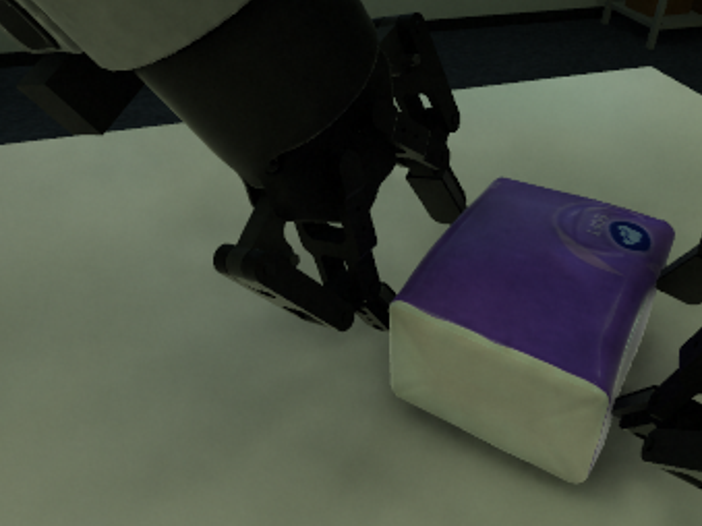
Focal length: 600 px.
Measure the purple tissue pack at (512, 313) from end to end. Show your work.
True size ≈ 11.1 cm
Edges: (410, 277), (633, 357)
Size in pixels = √((633 - 410)² + (357 - 277)²) = 237 px
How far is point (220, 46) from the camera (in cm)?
16.7
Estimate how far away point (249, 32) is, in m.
0.167
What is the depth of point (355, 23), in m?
0.191
